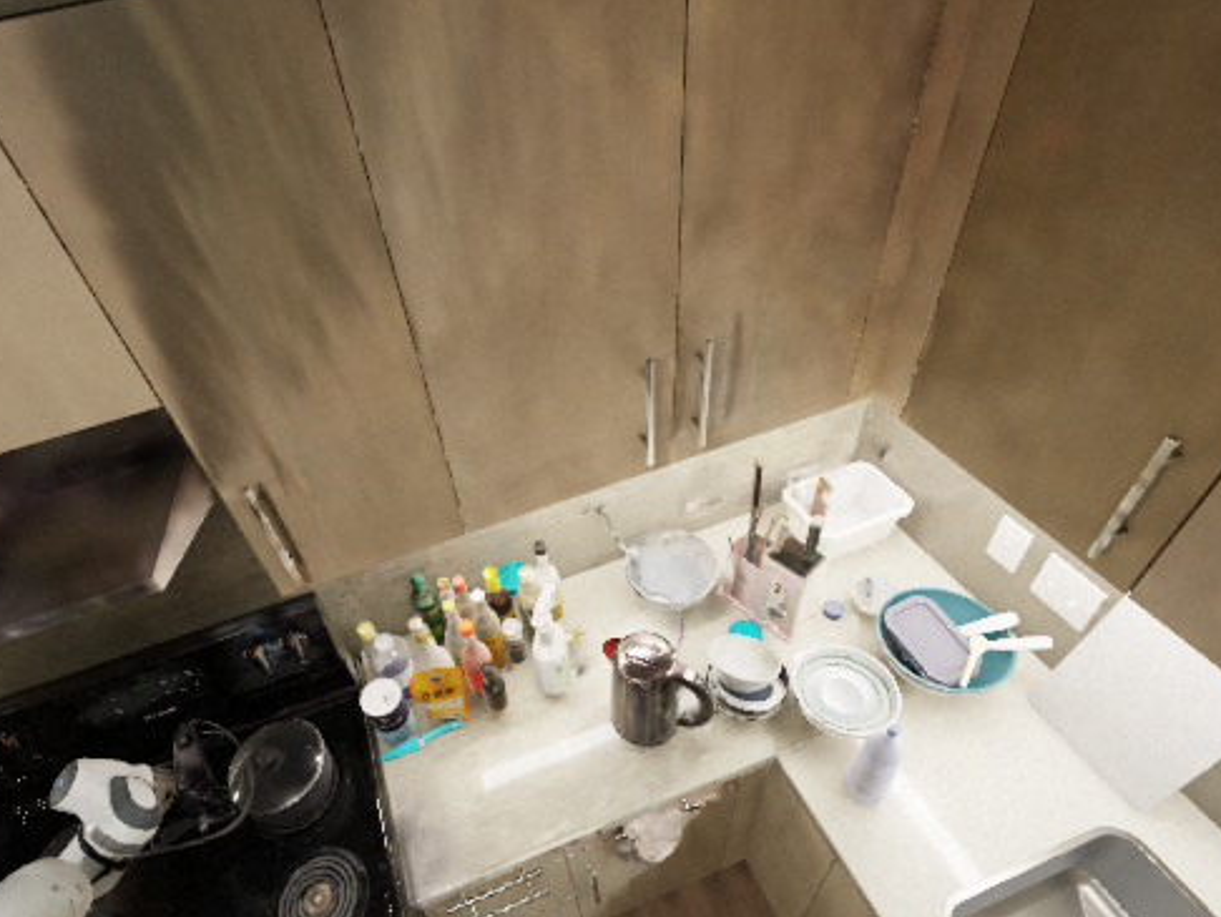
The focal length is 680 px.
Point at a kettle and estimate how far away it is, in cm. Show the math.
Pixel: (659, 714)
Opposite edges: (611, 696), (698, 674)
Size in the image = √((698 − 611)² + (696 − 674)²) = 90 px
Real size ≈ 18.3 cm
Distance = focal length × real size ÷ size in the image = 680 × 18.3 ÷ 90 = 138.3 cm
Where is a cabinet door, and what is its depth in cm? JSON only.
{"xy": [320, 455], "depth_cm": 94.8}
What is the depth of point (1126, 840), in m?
1.211
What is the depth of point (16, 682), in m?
1.412
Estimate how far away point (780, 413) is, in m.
1.203
